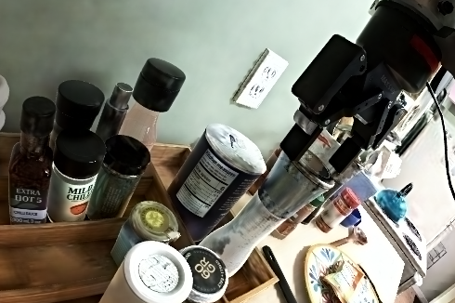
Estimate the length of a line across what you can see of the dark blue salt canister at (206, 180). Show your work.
True size: about 12.7 cm
Edge pixels: (178, 213), (245, 137)
Apparent size = sqrt((245 - 178)^2 + (213 - 137)^2) = 101 px
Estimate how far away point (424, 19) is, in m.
0.119
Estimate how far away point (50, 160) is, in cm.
19.3
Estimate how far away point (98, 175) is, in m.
0.247
